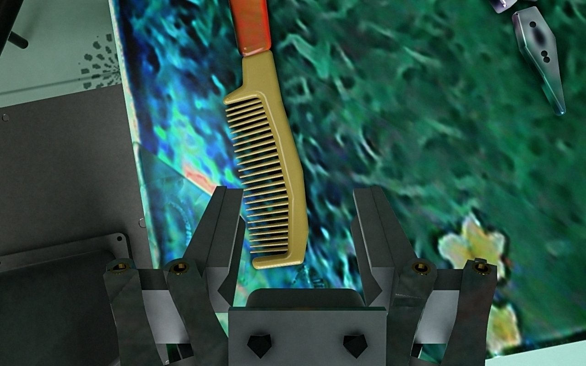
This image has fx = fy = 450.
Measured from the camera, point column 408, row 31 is twenty-eight centimetres away.
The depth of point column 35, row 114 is sixty centimetres.
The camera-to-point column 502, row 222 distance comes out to twenty-seven centimetres.
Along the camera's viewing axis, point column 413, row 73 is twenty-seven centimetres out.
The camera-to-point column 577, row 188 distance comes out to twenty-seven centimetres.
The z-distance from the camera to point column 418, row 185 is twenty-seven centimetres.
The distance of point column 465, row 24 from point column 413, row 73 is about four centimetres.
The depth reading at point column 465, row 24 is twenty-eight centimetres.
